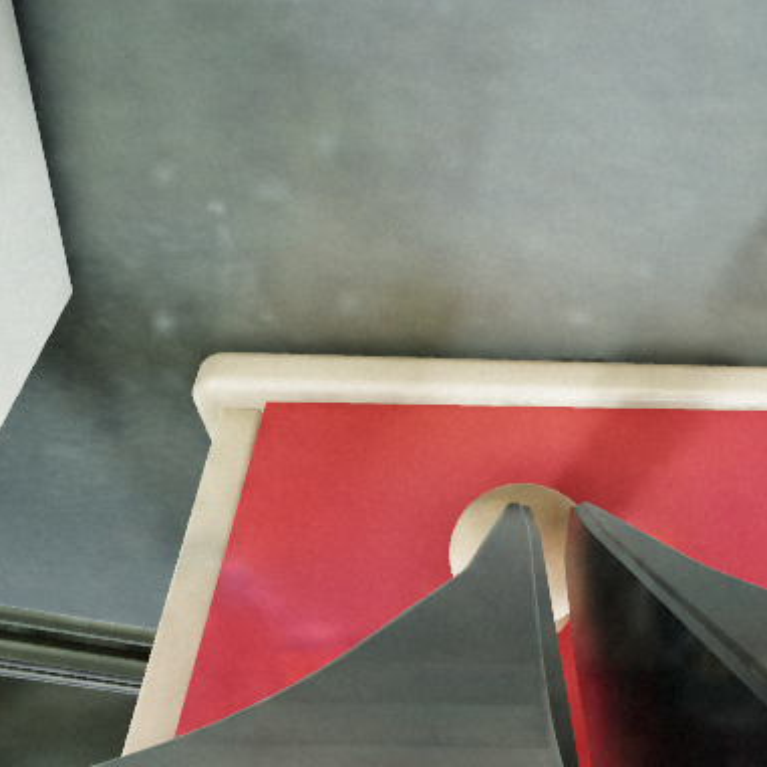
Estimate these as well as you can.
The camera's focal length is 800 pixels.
### Is the surface at 9,29 located on the left relative to the gripper in this image? Answer yes or no.
yes

### Along the approach direction, how far is the surface at 21,135 past the fingertips? Use centimeters.
5.6

### how much do we shift the wrist sideways to center the fingers on the surface at 21,135
Use centimeters.
8.3 to the left

### The surface at 459,343 closer than 10 centimeters to the fingertips? Answer yes or no.
yes

### Tool tip moves 4 centimeters along its heading. Still short of the surface at 9,29 afterwards? Answer yes or no.
yes

